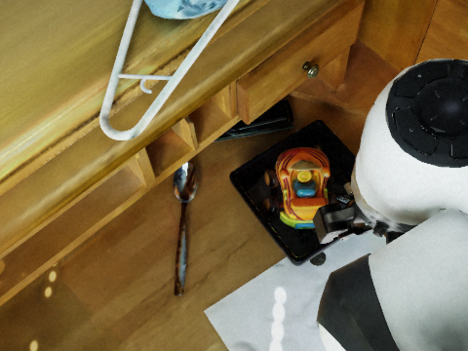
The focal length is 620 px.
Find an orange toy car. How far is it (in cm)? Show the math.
Position in the image: (311, 174)
Edges: (299, 147), (299, 229)
Size in pixels = 229 - 147 = 82 px
Physical size: about 12.0 cm
Depth = focal length * physical size / size in pixels = 620 * 12.0 / 82 = 90.7 cm
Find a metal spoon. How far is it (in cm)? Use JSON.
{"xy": [186, 181], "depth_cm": 95.1}
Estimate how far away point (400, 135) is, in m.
0.346
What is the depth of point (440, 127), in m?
0.340
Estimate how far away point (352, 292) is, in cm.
36.4
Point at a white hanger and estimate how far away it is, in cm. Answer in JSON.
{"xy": [214, 28], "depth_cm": 51.6}
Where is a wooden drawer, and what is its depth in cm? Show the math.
Position in the image: (316, 56)
Edges: (237, 107), (362, 14)
Size in pixels = sqrt((362 - 237)^2 + (107 - 14)^2) = 156 px
Physical size: about 21.2 cm
Depth = focal length * physical size / size in pixels = 620 * 21.2 / 156 = 84.3 cm
